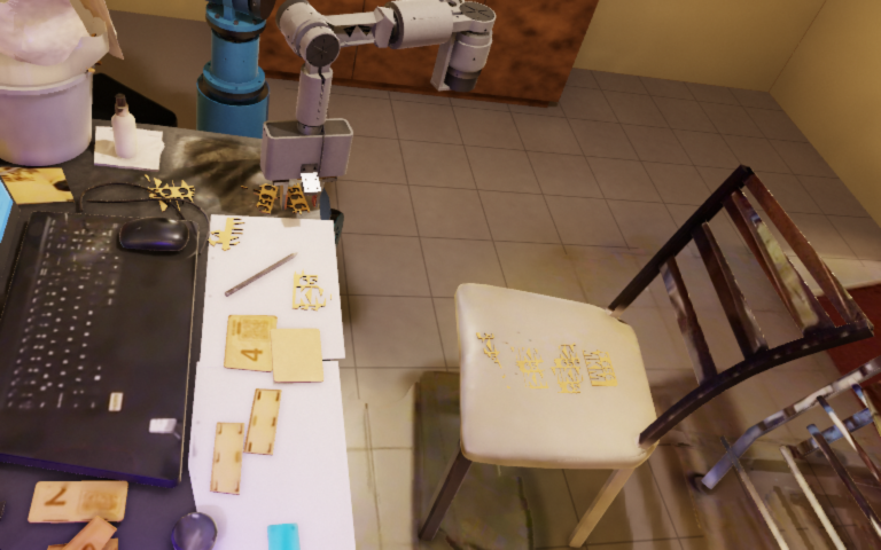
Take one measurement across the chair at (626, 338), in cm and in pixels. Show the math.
Actual span ≈ 80.6 cm
Edge pixels: (445, 469), (791, 221)
Span in the image = √((791 − 445)² + (469 − 221)²) = 426 px
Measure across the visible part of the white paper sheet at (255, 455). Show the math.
Actual span ≈ 19.5 cm
Edge pixels: (189, 456), (346, 455)
Span in the image = √((346 − 189)² + (456 − 455)²) = 157 px
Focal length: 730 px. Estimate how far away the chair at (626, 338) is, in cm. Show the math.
Depth = focal length × actual span ÷ span in the image = 730 × 80.6 ÷ 426 = 138.1 cm
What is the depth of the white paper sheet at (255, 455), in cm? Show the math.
Depth = focal length × actual span ÷ span in the image = 730 × 19.5 ÷ 157 = 90.7 cm
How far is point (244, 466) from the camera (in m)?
0.91
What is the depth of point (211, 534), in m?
0.83
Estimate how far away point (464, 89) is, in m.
1.29
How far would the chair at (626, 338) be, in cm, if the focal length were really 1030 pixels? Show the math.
Depth = focal length × actual span ÷ span in the image = 1030 × 80.6 ÷ 426 = 194.9 cm
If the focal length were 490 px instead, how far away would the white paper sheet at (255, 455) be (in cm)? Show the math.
Depth = focal length × actual span ÷ span in the image = 490 × 19.5 ÷ 157 = 60.9 cm
